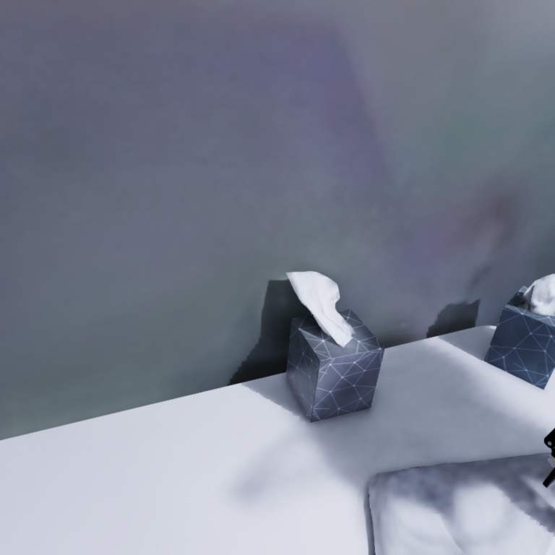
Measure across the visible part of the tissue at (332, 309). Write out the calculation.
Physical size ≈ 12.3 cm
Opposite edges: (302, 271), (351, 334)
Size in the image = √((351 - 302)² + (334 - 271)²) = 80 px
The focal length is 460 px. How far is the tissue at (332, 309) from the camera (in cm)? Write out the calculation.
Distance from the camera = focal length × physical size / size in the image = 460 × 12.3 / 80 = 70.7 cm
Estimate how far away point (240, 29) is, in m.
0.52
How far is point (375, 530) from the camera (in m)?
0.55
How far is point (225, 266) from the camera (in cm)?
67.3
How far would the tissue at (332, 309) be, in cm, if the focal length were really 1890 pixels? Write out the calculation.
Distance from the camera = focal length × physical size / size in the image = 1890 × 12.3 / 80 = 290.6 cm
